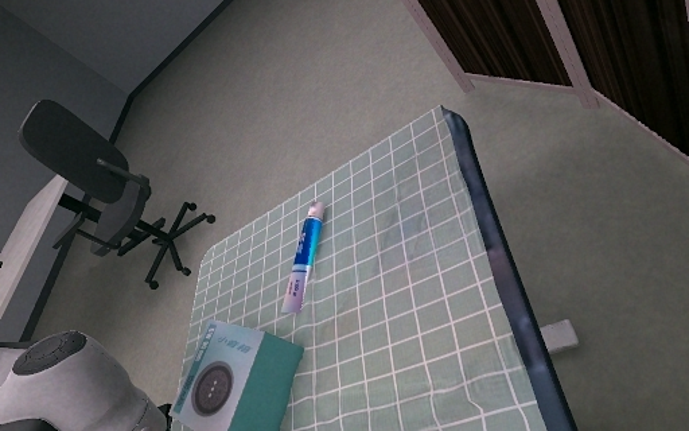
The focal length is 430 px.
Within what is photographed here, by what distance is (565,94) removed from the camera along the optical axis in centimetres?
152.9

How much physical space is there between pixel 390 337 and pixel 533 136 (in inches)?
46.72

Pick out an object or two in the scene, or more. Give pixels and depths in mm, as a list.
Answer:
- teal product box [245,373]: 632 mm

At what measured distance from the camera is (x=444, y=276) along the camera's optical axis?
0.607 metres

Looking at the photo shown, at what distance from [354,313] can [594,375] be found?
0.756 m

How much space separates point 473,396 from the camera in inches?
19.59

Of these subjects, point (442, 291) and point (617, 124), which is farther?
point (617, 124)

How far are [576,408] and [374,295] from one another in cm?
73.7

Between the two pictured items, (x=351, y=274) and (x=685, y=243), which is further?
(x=685, y=243)

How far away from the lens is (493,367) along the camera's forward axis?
0.502 meters

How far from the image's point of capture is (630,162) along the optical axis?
1267mm

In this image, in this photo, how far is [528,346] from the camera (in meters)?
0.492

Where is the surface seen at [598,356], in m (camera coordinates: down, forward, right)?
(0.353, 1.082, 0.636)

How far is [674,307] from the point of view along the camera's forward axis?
40.58 inches

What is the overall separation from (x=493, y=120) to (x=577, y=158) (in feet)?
1.302

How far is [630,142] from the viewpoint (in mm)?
1297

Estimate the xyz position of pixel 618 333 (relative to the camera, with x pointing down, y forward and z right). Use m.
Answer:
(0.294, 1.078, 0.685)

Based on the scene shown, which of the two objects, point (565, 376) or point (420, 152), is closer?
point (420, 152)
